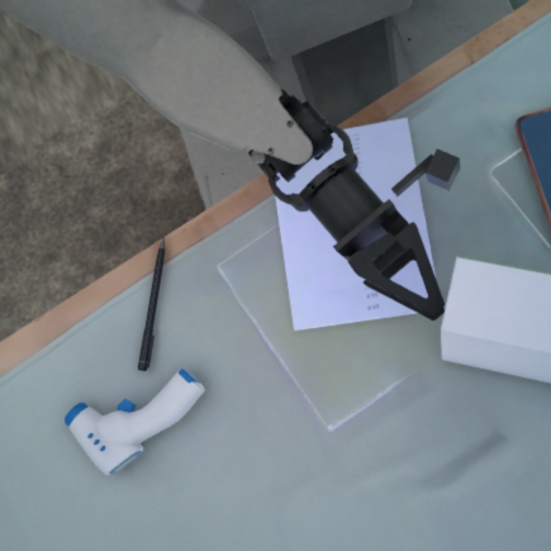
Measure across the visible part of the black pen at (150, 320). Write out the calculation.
True size ≈ 14.7 cm
Endpoints: (142, 370), (164, 240)
Apparent size = sqrt((164 - 142)^2 + (370 - 240)^2) = 132 px
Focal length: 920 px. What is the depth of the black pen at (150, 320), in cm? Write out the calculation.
Distance = focal length * true size / apparent size = 920 * 14.7 / 132 = 102.5 cm
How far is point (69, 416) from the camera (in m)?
0.980
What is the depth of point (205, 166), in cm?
134.2
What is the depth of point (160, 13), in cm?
80.3
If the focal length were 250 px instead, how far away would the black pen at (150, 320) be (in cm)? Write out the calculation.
Distance = focal length * true size / apparent size = 250 * 14.7 / 132 = 27.8 cm
